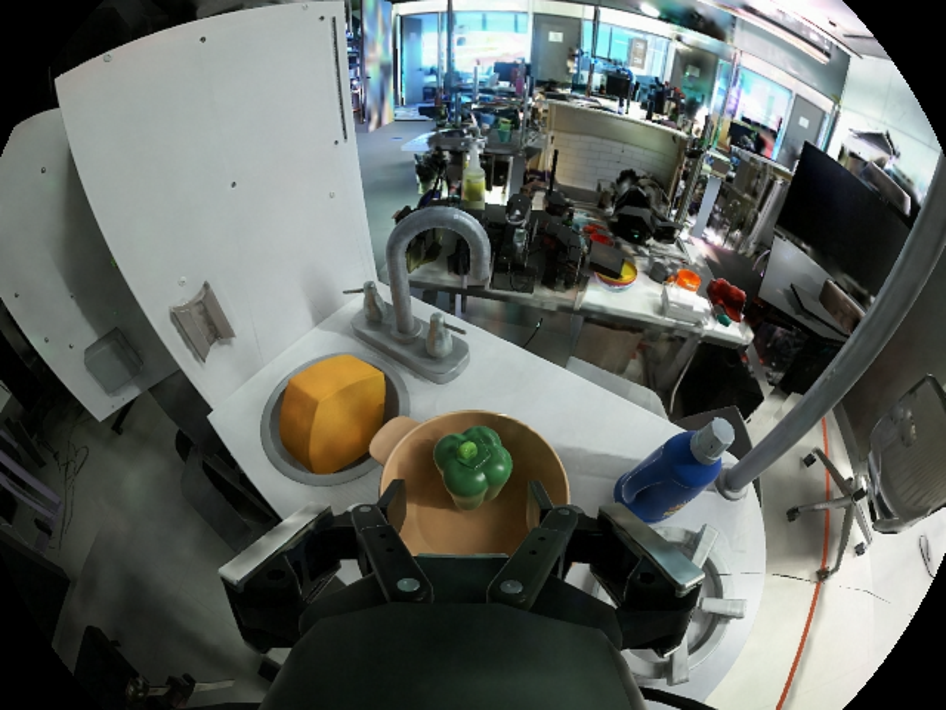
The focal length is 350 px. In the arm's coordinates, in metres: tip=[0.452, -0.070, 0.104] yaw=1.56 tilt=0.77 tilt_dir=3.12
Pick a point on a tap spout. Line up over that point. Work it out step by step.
Tap spout: at (404, 317)
Going straight down, the gripper lands at: (467, 529)
Offset right in the image ≈ -0.068 m
Offset up in the image ≈ 0.213 m
Image right, in the arm's axes = (cos(yaw), sin(yaw)) = (cos(1.56), sin(1.56)) = (0.011, 1.000)
Image up, in the arm's axes = (-sin(yaw), cos(yaw)) = (-1.000, 0.011)
Move = offset right × image right + offset up × image up = -0.068 × (0.011, 1.000) + 0.213 × (-1.000, 0.011) = (-0.214, -0.066) m
New position = tip + move = (0.452, -0.070) + (-0.214, -0.066) = (0.238, -0.136) m
Distance to move = √((-0.214)² + (-0.066)²) = 0.224 m
Lined up before the move (within 0.02 m)? 0.224 ≥ 0.02, so no
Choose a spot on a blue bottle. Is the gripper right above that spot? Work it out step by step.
Blue bottle: at (646, 493)
Going straight down, the gripper lands at: (467, 529)
Offset right in the image ≈ 0.132 m
Offset up in the image ≈ 0.012 m
Image right, in the arm's axes = (cos(yaw), sin(yaw)) = (cos(1.56), sin(1.56)) = (0.011, 1.000)
Image up, in the arm's axes = (-sin(yaw), cos(yaw)) = (-1.000, 0.011)
Move = offset right × image right + offset up × image up = 0.132 × (0.011, 1.000) + 0.012 × (-1.000, 0.011) = (-0.011, 0.132) m
New position = tip + move = (0.452, -0.070) + (-0.011, 0.132) = (0.441, 0.062) m
Distance to move = √((-0.011)² + 0.132²) = 0.132 m
Lined up (within 0.02 m)? 0.132 ≥ 0.02, so no
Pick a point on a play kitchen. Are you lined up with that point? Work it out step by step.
Play kitchen: at (226, 271)
Going straight down, the gripper lands at: (467, 529)
Offset right in the image ≈ -0.243 m
Offset up in the image ≈ 0.191 m
Image right, in the arm's axes = (cos(yaw), sin(yaw)) = (cos(1.56), sin(1.56)) = (0.011, 1.000)
Image up, in the arm's axes = (-sin(yaw), cos(yaw)) = (-1.000, 0.011)
Move = offset right × image right + offset up × image up = -0.243 × (0.011, 1.000) + 0.191 × (-1.000, 0.011) = (-0.194, -0.241) m
New position = tip + move = (0.452, -0.070) + (-0.194, -0.241) = (0.258, -0.311) m
Distance to move = √((-0.194)² + (-0.241)²) = 0.309 m
Lined up (within 0.02 m)? 0.309 ≥ 0.02, so no
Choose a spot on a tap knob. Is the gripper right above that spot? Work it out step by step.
Tap knob: at (441, 346)
Going straight down, the gripper lands at: (467, 529)
Offset right in the image ≈ -0.028 m
Offset up in the image ≈ 0.182 m
Image right, in the arm's axes = (cos(yaw), sin(yaw)) = (cos(1.56), sin(1.56)) = (0.011, 1.000)
Image up, in the arm's axes = (-sin(yaw), cos(yaw)) = (-1.000, 0.011)
Move = offset right × image right + offset up × image up = -0.028 × (0.011, 1.000) + 0.182 × (-1.000, 0.011) = (-0.182, -0.026) m
New position = tip + move = (0.452, -0.070) + (-0.182, -0.026) = (0.270, -0.096) m
Distance to move = √((-0.182)² + (-0.026)²) = 0.184 m
Lined up (within 0.02 m)? 0.184 ≥ 0.02, so no
